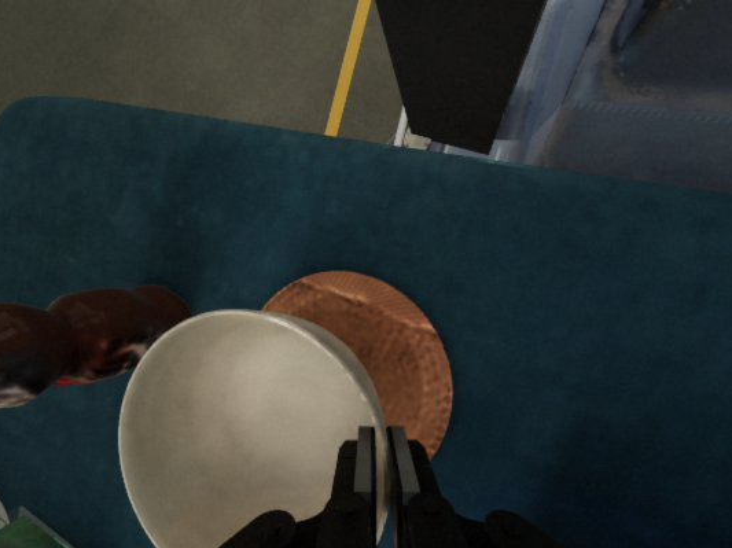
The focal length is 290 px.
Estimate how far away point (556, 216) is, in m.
0.172
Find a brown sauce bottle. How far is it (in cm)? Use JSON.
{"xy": [26, 364], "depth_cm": 15.0}
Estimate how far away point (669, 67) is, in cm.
26.0
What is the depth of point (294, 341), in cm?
16.0
